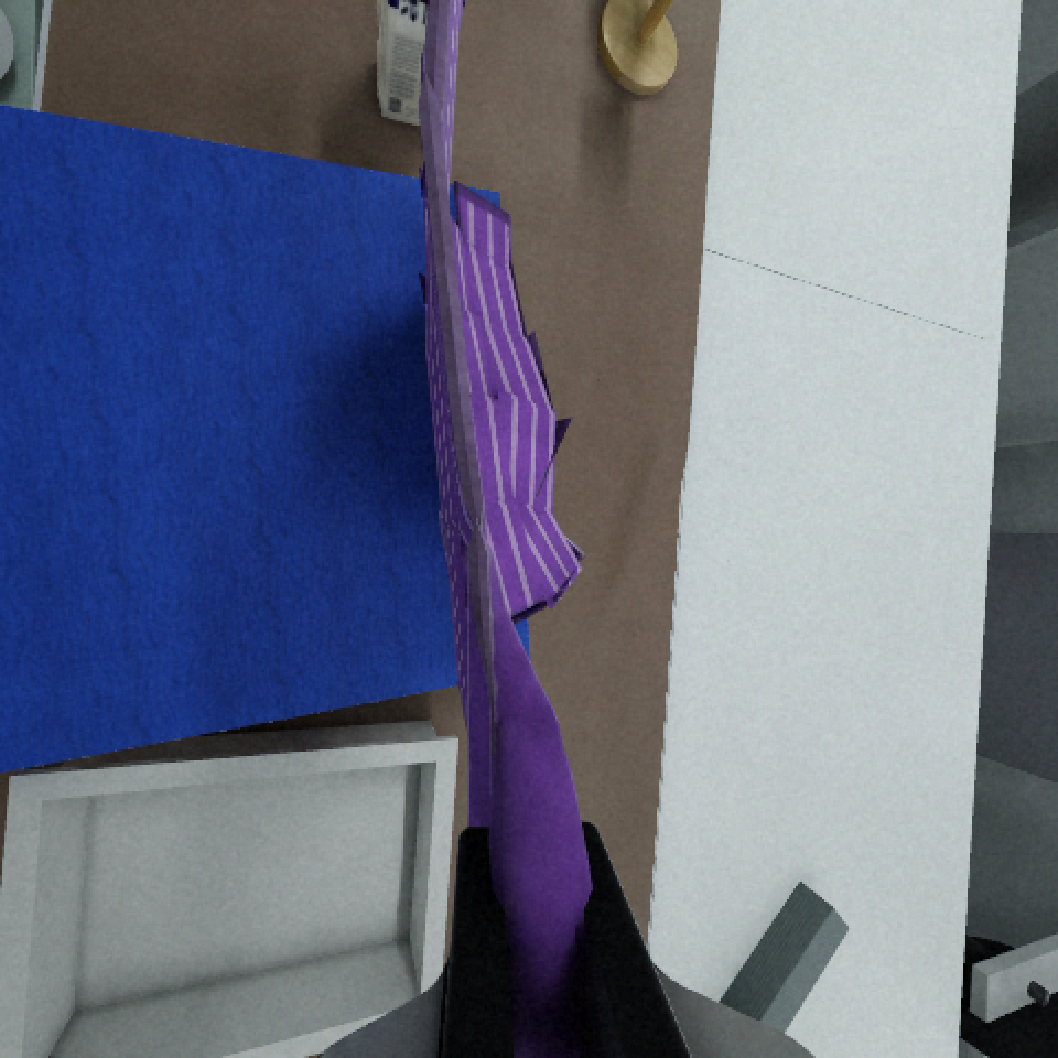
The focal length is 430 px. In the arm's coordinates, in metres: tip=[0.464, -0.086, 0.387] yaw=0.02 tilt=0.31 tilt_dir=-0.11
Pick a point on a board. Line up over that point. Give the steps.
Board: at (166, 545)
Where the gripper would land: (376, 587)
Error right in the image ≈ -0.168 m
Error up in the image ≈ 0.042 m
Image right, in the arm's axes = (cos(yaw), sin(yaw)) = (cos(0.02), sin(0.02)) = (1.000, 0.020)
Image up, in the arm's axes = (-sin(yaw), cos(yaw)) = (-0.020, 1.000)
Move = error right × image right + error up × image up = -0.168 × (1.000, 0.020) + 0.042 × (-0.020, 1.000) = (-0.169, 0.039) m
Target = tip + move = (0.464, -0.086) + (-0.169, 0.039) = (0.295, -0.047) m
Length of the move = √((-0.169)² + 0.039²) = 0.173 m
Already lined up (within 0.02 m)? 0.173 ≥ 0.02, so no
